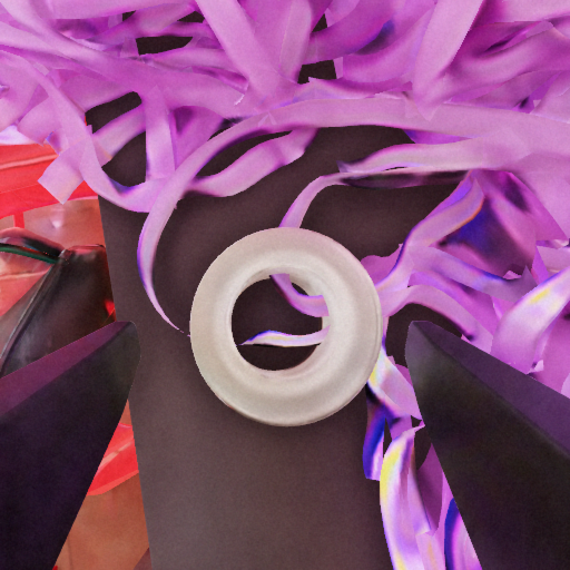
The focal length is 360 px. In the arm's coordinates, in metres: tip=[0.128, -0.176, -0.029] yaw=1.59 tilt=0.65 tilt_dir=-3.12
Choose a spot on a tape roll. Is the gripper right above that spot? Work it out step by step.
Tape roll: pixel (331, 273)
Where the gripper would land: (274, 342)
Gap right in the picture ≈ 0.014 m
Gap up in the picture ≈ 0.017 m
Picture right, in the arm's axes = (cos(yaw), sin(yaw)) = (cos(1.59), sin(1.59)) = (-0.019, 1.000)
Picture up, in the arm's axes = (-sin(yaw), cos(yaw)) = (-1.000, -0.019)
Move = gap right × picture right + gap up × picture up = 0.014 × (-0.019, 1.000) + 0.017 × (-1.000, -0.019) = (-0.017, 0.014) m
New position = tip + move = (0.128, -0.176) + (-0.017, 0.014) = (0.111, -0.162) m
Length of the move = √((-0.017)² + 0.014²) = 0.022 m
Lined up (within 0.02 m)? 0.022 ≥ 0.02, so no
